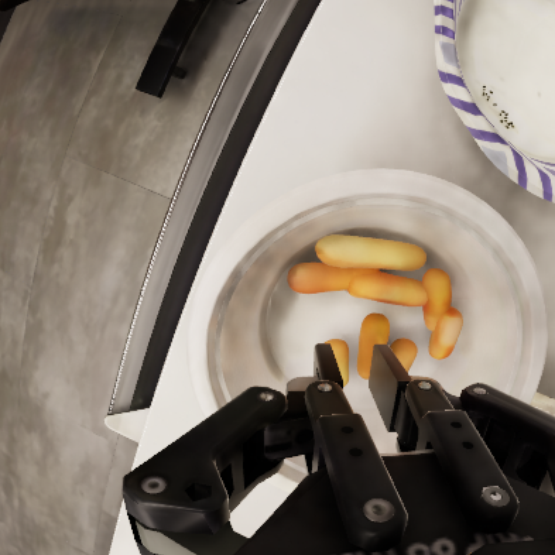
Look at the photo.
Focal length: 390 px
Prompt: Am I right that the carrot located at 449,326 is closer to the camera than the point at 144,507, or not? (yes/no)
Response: No.

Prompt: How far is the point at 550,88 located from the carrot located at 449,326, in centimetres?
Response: It comes to 14.5 centimetres.

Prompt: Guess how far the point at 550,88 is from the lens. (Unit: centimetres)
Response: It's about 16.1 centimetres away.

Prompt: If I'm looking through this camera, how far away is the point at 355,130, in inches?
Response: Roughly 7.1 inches from the viewpoint.

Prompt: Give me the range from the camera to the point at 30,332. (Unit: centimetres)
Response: Depth: 120.3 centimetres.

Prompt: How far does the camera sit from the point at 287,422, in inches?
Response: About 4.3 inches.

